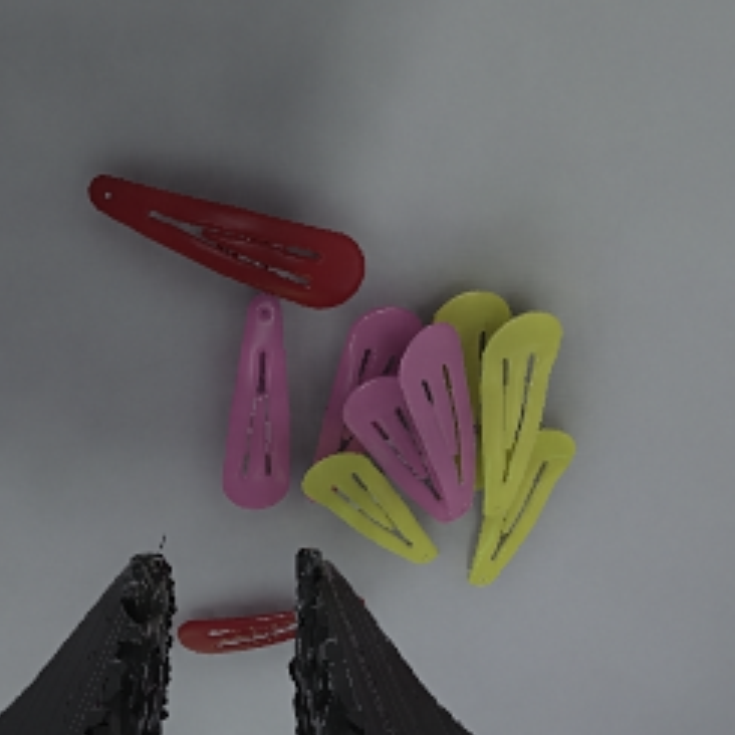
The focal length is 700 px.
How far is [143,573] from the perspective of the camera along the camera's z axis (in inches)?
3.00

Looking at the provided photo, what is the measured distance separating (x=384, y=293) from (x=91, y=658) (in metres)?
0.078

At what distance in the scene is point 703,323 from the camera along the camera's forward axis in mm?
135

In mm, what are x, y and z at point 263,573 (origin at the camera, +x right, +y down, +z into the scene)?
(-24, 47, 151)

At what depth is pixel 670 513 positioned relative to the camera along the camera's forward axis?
157mm

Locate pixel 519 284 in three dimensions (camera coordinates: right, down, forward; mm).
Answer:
(24, -13, 125)

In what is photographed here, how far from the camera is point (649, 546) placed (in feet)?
0.529

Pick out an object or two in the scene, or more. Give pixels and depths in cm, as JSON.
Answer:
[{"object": "pink hair clip", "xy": [254, 492], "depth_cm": 13.4}, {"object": "red hair clip", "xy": [347, 269], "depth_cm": 11.6}, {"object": "yellow hair clip", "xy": [555, 453], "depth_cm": 13.9}]

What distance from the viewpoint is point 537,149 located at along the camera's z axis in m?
0.115

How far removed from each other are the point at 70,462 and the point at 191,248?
52 mm

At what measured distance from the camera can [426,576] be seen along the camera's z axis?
0.157 metres

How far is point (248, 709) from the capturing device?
174 mm

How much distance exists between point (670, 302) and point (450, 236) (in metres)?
0.041

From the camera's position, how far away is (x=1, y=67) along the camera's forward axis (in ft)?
0.317
